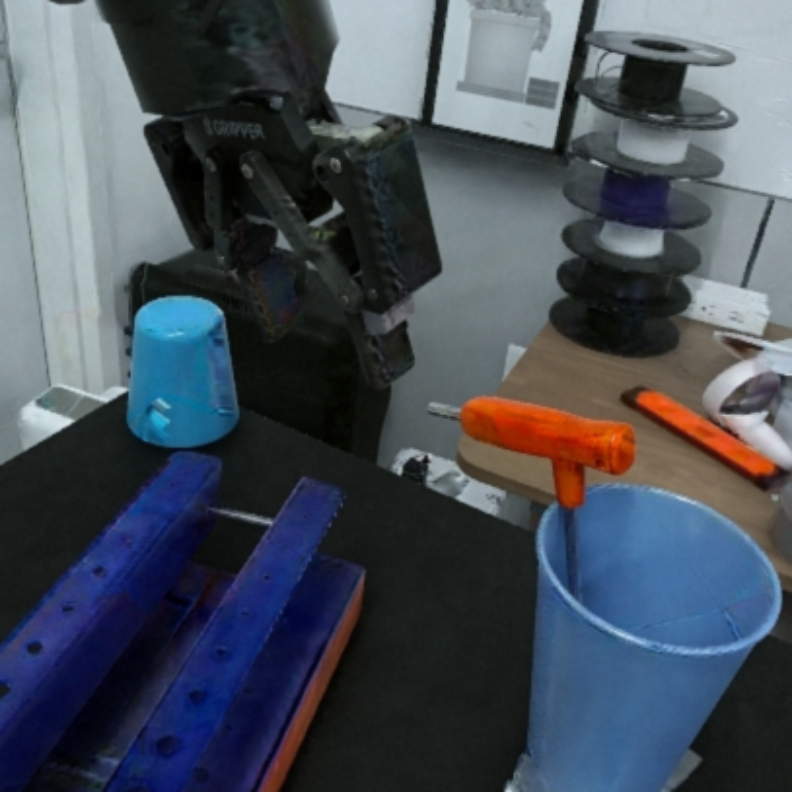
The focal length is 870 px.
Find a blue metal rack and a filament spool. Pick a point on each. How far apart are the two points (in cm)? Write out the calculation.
Blue metal rack: at (144, 650), depth ≈ 43.5 cm
Filament spool: at (670, 250), depth ≈ 126.0 cm
Offset in the image plane ≈ 61.8 cm
Depth offset = 126.0 - 43.5 = 82.5 cm
Total distance = sqrt(offset in the image plane^2 + depth offset^2) = sqrt(61.8^2 + 82.5^2) = 103.1 cm
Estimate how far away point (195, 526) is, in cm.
43.9
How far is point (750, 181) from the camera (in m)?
1.350
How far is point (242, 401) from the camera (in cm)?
166.7
